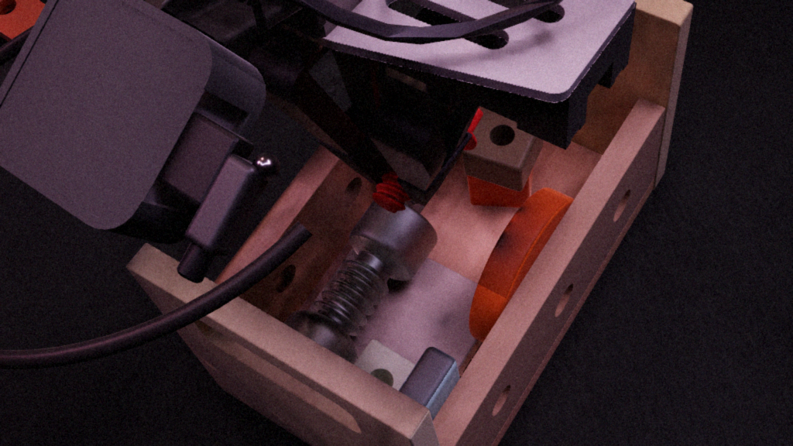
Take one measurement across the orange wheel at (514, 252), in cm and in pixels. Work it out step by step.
Physical span ≈ 6.6 cm
Edge pixels: (468, 325), (555, 189)
Span in the image = √((555 − 468)² + (325 − 189)²) = 161 px
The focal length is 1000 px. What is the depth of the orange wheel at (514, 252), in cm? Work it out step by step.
Distance = focal length × physical span / span in the image = 1000 × 6.6 / 161 = 41.0 cm
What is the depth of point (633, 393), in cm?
44.7
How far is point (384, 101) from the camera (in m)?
0.293
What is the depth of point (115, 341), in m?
0.202
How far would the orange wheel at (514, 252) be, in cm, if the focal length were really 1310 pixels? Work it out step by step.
Distance = focal length × physical span / span in the image = 1310 × 6.6 / 161 = 53.7 cm
